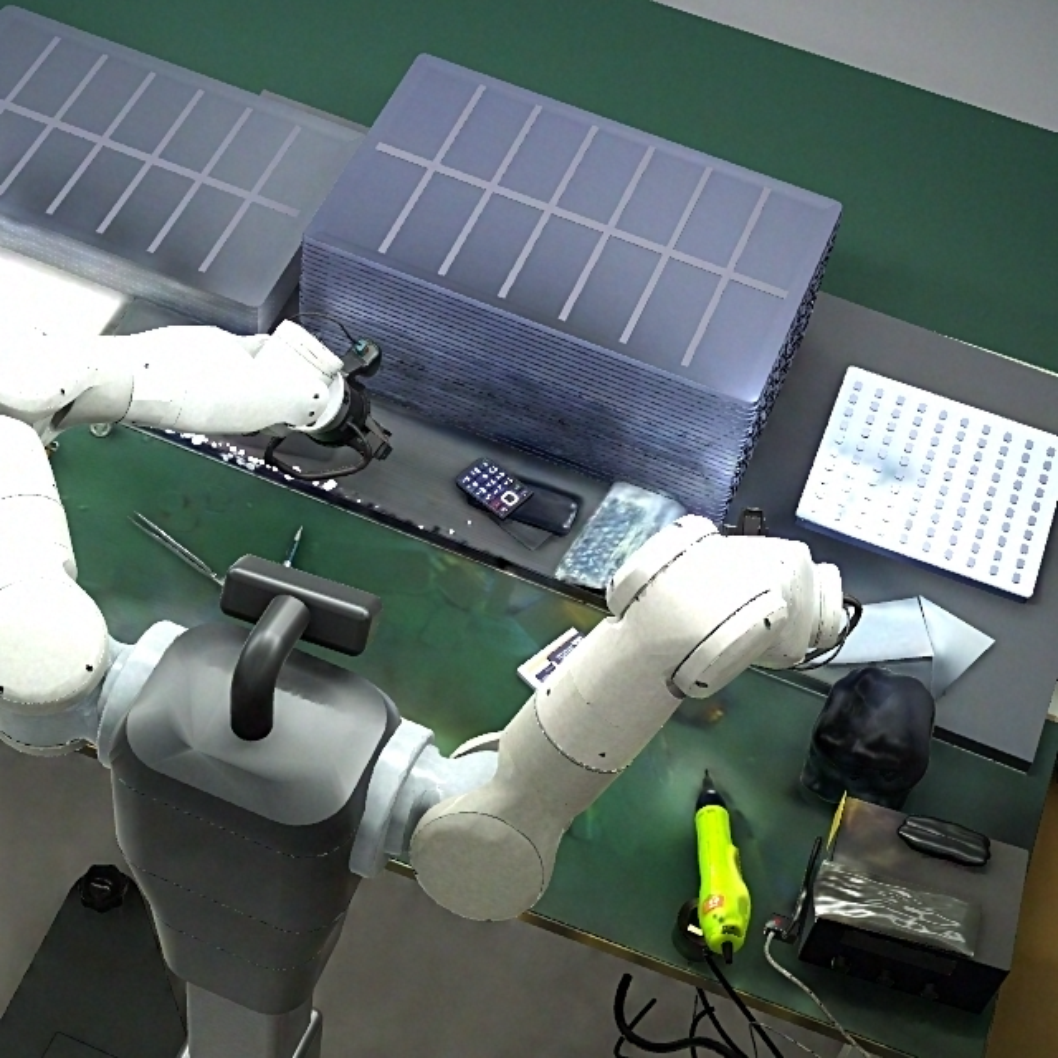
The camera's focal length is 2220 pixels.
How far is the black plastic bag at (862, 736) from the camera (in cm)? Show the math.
Actual span ≈ 12.2 cm
Edge pixels: (813, 724), (930, 753)
Span in the image = √((930 - 813)² + (753 - 724)²) = 121 px
Depth = focal length · actual span / span in the image = 2220 · 12.2 / 121 = 223.8 cm
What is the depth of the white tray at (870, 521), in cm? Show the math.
Actual span ≈ 27.4 cm
Edge pixels: (821, 441), (1051, 520)
Span in the image = √((1051 - 821)² + (520 - 441)²) = 243 px
Depth = focal length · actual span / span in the image = 2220 · 27.4 / 243 = 250.3 cm
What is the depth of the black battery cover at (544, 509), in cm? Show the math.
Actual span ≈ 6.0 cm
Edge pixels: (524, 502), (575, 520)
Span in the image = √((575 - 524)² + (520 - 502)²) = 54 px
Depth = focal length · actual span / span in the image = 2220 · 6.0 / 54 = 246.7 cm
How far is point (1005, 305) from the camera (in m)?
2.77
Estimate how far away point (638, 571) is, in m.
1.63
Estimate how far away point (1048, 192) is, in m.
2.89
